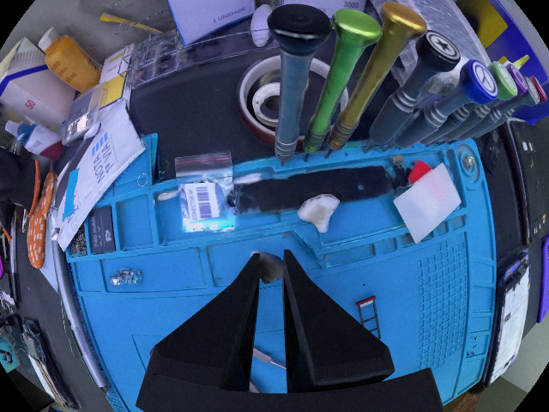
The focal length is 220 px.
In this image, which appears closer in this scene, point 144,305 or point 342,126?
point 342,126

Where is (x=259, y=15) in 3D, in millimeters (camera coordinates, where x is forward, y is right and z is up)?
(161, -15, 192)

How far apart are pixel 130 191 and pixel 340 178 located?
6.43 inches

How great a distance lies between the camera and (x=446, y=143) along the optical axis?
0.479 feet

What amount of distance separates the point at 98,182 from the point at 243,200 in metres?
0.137

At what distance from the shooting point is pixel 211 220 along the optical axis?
0.503ft

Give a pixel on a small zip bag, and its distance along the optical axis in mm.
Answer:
[196, 194], 148 mm

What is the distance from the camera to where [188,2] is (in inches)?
4.65

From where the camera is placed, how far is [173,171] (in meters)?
0.161

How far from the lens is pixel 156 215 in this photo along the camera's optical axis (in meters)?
0.146

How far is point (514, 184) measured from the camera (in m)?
0.147

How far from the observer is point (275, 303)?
146 mm

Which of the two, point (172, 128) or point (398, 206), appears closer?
point (398, 206)

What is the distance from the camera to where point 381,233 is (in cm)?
14.8

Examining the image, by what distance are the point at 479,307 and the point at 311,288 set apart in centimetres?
22.7

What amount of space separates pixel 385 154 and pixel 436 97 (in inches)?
3.19

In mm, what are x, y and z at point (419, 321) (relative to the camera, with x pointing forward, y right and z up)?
(140, 125, -99)

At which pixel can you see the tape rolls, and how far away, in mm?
(263, 132), 146 mm

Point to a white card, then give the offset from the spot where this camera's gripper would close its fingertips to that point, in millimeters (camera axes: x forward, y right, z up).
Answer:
[437,184], offset (26, 133, 46)

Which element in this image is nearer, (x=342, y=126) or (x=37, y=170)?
(x=342, y=126)

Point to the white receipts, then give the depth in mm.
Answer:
[109,152], 156 mm
